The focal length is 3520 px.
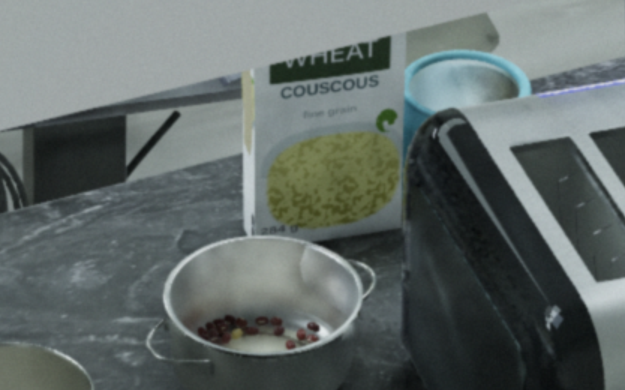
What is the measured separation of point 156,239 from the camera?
2.22m

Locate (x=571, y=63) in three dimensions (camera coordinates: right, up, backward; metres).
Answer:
(0.293, 0.148, -3.980)

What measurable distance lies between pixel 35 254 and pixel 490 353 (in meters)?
0.40

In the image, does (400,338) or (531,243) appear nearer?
(531,243)

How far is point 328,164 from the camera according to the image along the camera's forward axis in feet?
7.19

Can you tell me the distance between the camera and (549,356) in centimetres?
186.0

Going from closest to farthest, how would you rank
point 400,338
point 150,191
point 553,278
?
point 553,278 < point 400,338 < point 150,191

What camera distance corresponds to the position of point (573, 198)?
2017 millimetres

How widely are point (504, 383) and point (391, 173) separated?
0.33 metres

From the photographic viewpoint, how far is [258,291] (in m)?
2.15

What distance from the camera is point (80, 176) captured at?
8.725 ft

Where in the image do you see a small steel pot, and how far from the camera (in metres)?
(192, 296), 2.121 metres

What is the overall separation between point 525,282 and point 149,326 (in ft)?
1.11

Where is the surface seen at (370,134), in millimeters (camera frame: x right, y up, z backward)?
(36, 38, -2188)

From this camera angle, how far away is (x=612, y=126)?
1999 millimetres

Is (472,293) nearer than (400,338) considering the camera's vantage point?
Yes

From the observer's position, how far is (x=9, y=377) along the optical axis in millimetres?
1818

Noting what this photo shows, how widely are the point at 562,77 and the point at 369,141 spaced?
237 mm
